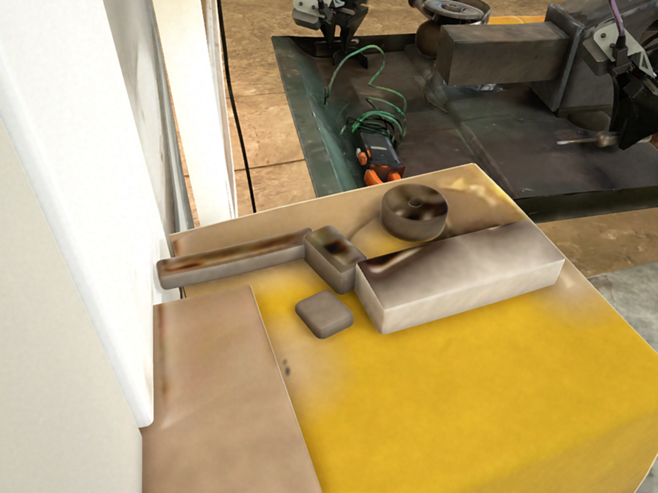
From the viewpoint of this photo, the small dark roller at (427, 220) is 320 mm away.
Of the two, the spot at (453, 272) and the spot at (467, 484), the farther is the spot at (453, 272).
The distance from the camera to the spot at (214, 468) comes out to 221 mm.
